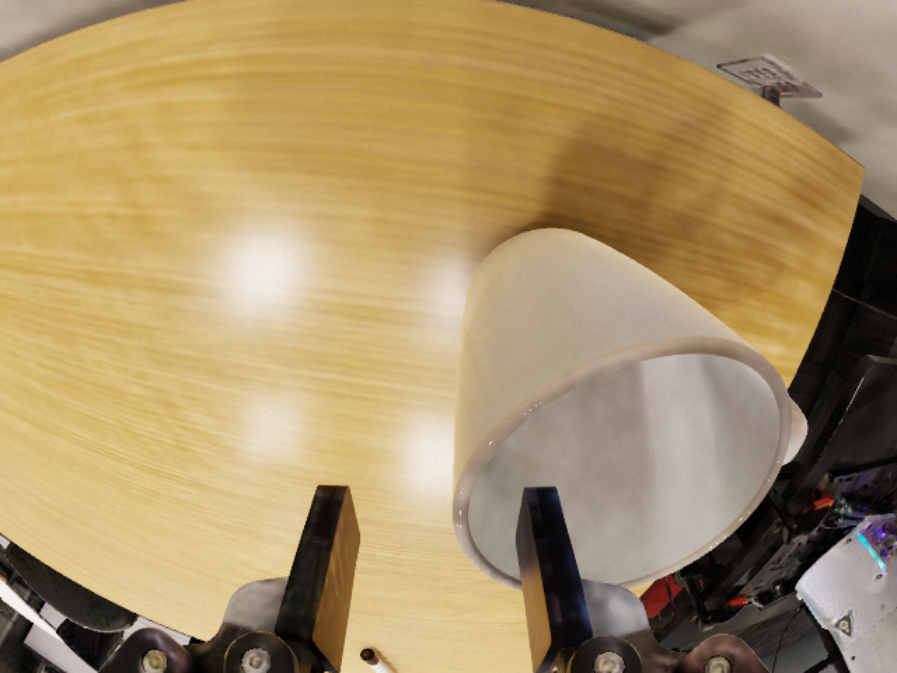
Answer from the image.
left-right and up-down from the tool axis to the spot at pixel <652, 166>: 9.6 centimetres right / 7.4 centimetres up
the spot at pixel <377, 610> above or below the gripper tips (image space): below
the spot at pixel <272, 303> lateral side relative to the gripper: left
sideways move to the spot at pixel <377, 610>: 6.6 centimetres left
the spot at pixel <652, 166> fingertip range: 16.9 centimetres
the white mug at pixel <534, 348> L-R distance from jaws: 2.0 centimetres right
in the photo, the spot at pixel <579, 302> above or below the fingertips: above
